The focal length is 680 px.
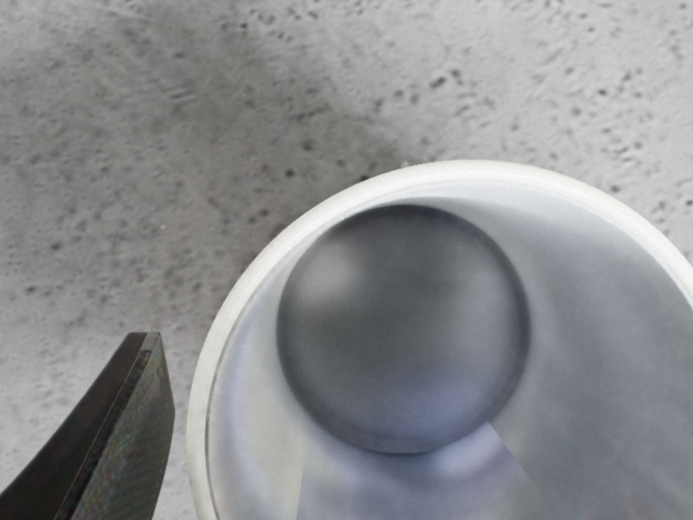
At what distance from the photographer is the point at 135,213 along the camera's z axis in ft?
0.625

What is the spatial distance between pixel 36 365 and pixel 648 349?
0.160 metres

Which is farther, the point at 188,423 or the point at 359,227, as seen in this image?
the point at 359,227

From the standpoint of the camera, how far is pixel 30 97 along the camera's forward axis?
0.615 feet

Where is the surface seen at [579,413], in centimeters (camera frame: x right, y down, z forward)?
(5.1, 3.4, 14.9)

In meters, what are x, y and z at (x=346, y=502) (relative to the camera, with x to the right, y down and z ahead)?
(0.000, 0.055, 0.154)

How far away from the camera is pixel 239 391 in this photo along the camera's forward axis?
12.4 cm

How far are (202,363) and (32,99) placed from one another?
0.419 ft

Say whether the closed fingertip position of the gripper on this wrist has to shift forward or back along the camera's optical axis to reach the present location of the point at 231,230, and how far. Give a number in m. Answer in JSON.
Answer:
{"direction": "forward", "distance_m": 0.071}

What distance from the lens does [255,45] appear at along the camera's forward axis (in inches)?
7.39

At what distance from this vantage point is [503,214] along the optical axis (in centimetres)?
14.1

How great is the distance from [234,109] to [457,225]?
0.228ft

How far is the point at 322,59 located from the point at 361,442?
0.107 m

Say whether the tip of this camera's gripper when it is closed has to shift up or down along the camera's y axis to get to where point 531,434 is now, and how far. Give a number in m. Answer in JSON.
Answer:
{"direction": "down", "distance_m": 0.023}

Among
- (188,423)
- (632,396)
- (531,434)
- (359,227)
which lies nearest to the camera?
(188,423)

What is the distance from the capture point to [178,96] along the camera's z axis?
0.617 feet

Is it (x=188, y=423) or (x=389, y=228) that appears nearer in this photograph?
(x=188, y=423)

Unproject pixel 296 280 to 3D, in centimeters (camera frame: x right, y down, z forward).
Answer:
(-1.4, 0.6, 18.8)

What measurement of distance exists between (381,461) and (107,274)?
0.092m

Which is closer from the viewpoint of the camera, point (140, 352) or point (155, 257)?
point (140, 352)

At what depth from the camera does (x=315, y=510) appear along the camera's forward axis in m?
0.140

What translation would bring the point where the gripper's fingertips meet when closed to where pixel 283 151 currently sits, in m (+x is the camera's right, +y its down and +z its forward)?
(-0.033, -0.050, 0.070)

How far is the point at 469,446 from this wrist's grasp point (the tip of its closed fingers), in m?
0.074

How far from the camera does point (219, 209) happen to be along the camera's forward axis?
0.626 ft

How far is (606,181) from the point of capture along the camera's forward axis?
19.3 centimetres

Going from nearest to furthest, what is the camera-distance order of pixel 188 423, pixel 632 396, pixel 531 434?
pixel 188 423 < pixel 632 396 < pixel 531 434

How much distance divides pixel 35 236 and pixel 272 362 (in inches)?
3.04
